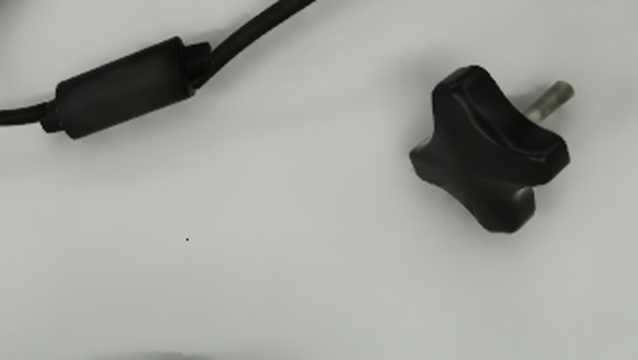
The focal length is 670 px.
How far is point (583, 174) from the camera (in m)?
0.171
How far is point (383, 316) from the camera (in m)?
0.176
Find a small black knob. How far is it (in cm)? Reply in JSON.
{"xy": [494, 181], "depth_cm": 15.2}
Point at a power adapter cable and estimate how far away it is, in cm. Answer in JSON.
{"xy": [123, 87], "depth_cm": 18.8}
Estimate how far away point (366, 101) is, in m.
0.189
